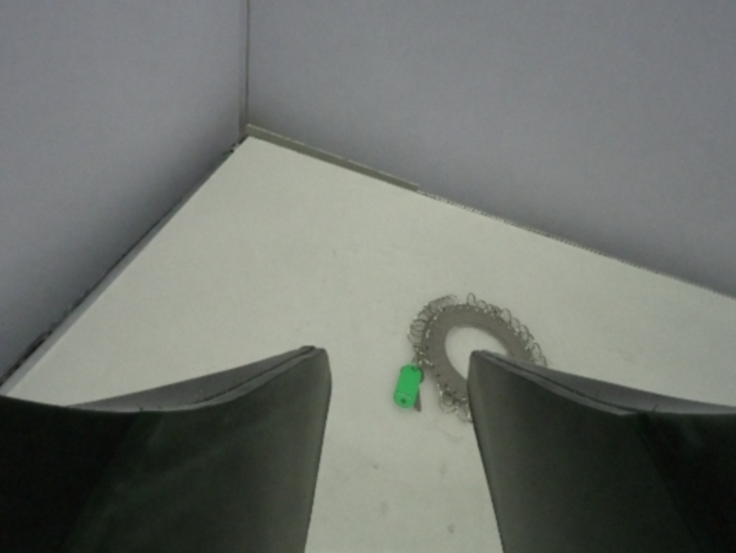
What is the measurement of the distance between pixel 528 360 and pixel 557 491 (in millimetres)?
445

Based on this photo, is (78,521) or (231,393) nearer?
(78,521)

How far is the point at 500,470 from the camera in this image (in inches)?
3.26

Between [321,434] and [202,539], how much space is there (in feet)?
0.201

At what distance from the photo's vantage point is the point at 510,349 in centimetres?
47.1

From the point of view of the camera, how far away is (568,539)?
0.174 feet

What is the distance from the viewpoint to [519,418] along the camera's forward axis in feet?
0.230

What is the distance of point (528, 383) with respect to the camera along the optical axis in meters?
0.066

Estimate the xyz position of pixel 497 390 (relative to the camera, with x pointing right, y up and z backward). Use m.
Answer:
(0.027, -0.024, -0.083)

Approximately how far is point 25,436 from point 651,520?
5.0 centimetres

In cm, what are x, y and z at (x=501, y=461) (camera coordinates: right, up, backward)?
(2.7, -3.8, -8.2)

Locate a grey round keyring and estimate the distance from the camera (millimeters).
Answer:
[443,325], 470 millimeters

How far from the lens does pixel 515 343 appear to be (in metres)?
0.479

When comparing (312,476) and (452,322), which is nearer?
(312,476)

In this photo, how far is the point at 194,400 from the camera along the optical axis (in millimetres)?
49

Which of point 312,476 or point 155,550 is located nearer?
point 155,550

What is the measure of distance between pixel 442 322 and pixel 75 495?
45.7cm

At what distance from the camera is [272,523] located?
0.212 feet
